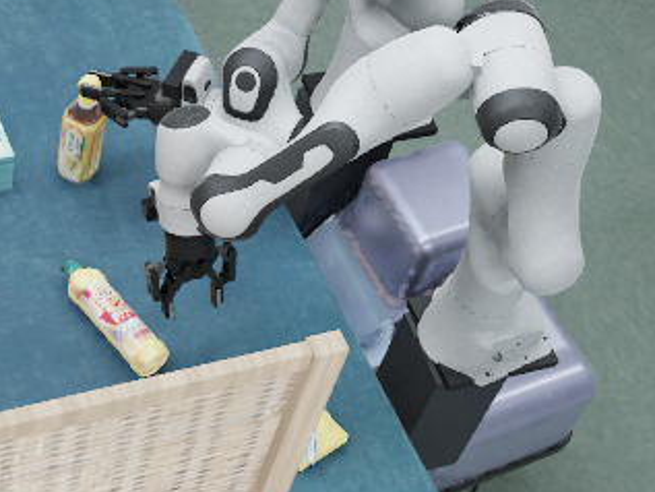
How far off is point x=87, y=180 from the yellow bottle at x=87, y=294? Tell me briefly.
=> ~0.26 m
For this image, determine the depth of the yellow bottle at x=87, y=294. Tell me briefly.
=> 2.35 m.
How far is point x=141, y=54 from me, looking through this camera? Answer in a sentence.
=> I'd estimate 2.73 m.
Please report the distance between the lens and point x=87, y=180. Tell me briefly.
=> Looks like 2.53 m.
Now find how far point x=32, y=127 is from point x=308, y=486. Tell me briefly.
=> Roughly 0.79 m in a straight line.
